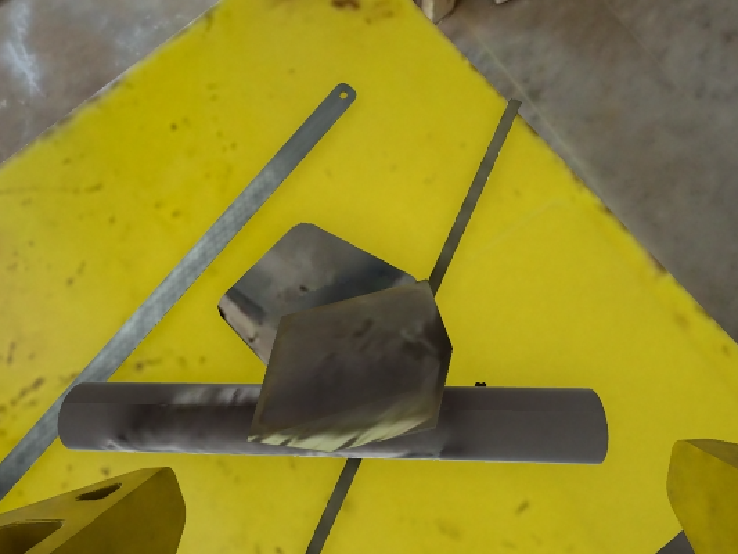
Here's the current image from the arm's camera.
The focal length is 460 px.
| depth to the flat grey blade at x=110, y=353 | 22.4 centimeters |
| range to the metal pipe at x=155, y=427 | 18.9 centimeters |
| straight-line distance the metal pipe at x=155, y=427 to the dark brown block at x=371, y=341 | 10.1 centimeters |
